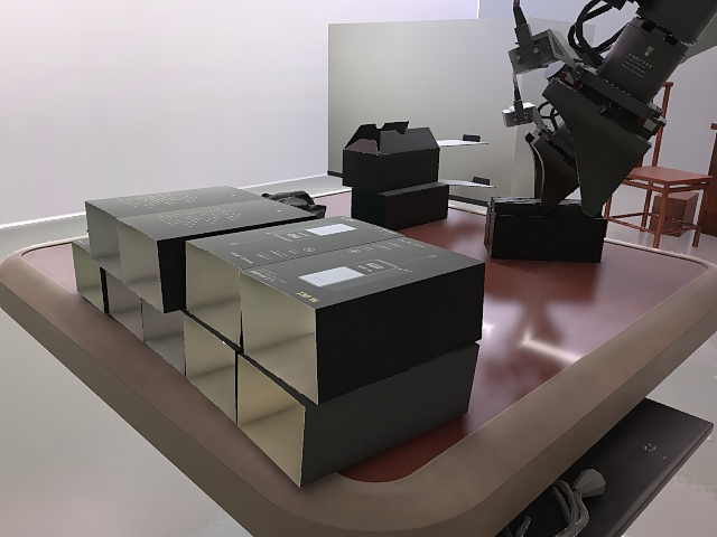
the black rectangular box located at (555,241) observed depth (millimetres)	982
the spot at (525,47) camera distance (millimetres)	564
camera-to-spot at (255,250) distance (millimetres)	530
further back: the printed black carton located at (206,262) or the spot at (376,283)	printed black carton located at (206,262)
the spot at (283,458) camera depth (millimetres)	483
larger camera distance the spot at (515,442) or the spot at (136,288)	spot at (136,288)
